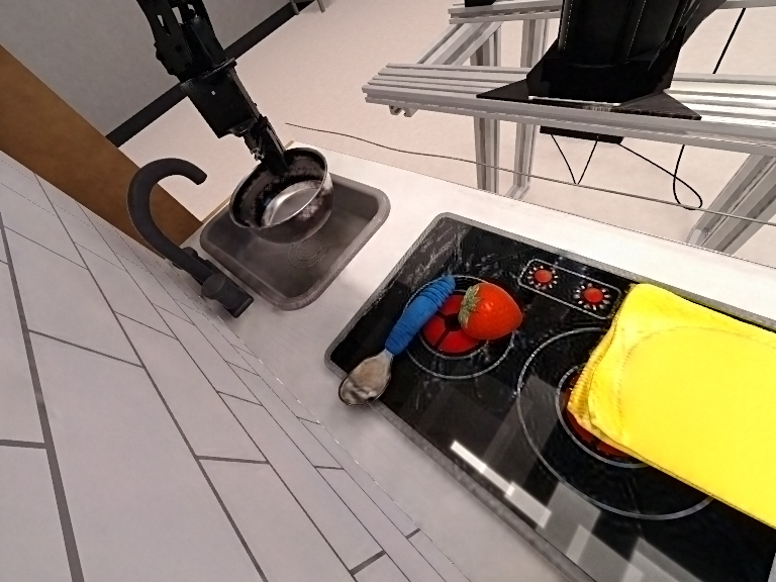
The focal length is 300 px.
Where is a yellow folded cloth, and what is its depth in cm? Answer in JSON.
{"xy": [666, 364], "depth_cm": 18.4}
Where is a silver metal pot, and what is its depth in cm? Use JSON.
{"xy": [285, 207], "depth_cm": 37.4}
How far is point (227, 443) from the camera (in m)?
0.11
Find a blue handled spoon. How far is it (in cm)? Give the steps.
Pixel: (373, 386)
Edges: (346, 405), (455, 282)
Apparent span = sqrt((455 - 346)^2 + (405 - 282)^2) = 164 px
Physical span ≈ 12.9 cm
Distance from the camera = focal length * physical span / apparent span = 300 * 12.9 / 164 = 23.6 cm
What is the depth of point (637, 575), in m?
0.15
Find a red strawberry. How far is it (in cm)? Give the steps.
Pixel: (486, 318)
Edges: (461, 326), (511, 297)
Apparent span = sqrt((511 - 461)^2 + (326 - 297)^2) = 58 px
Physical span ≈ 3.9 cm
Distance from the camera = focal length * physical span / apparent span = 300 * 3.9 / 58 = 20.2 cm
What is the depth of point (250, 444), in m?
0.12
